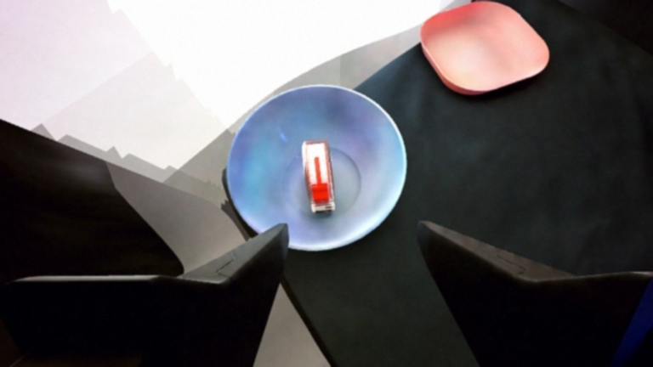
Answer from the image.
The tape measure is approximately 24 millimeters in width.
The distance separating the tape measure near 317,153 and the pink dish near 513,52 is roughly 308 millimeters.
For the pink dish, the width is 139 millimeters.
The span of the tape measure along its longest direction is 73 millimeters.
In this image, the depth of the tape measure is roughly 190 millimeters.
